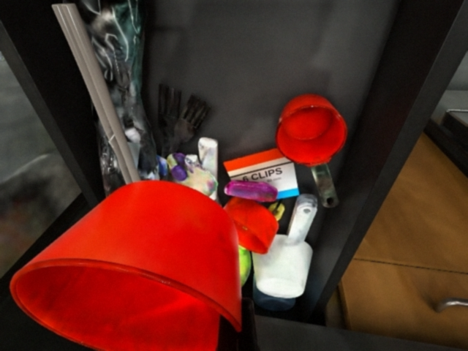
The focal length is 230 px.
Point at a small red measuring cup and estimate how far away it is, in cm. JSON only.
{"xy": [315, 126], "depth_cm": 22.4}
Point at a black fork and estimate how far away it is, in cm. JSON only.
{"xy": [169, 120], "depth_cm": 24.7}
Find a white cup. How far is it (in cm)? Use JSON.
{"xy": [272, 279], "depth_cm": 28.9}
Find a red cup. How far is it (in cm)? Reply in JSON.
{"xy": [118, 297], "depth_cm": 13.4}
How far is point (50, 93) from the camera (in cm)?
17.8
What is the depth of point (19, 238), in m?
0.218
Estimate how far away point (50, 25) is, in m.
0.174
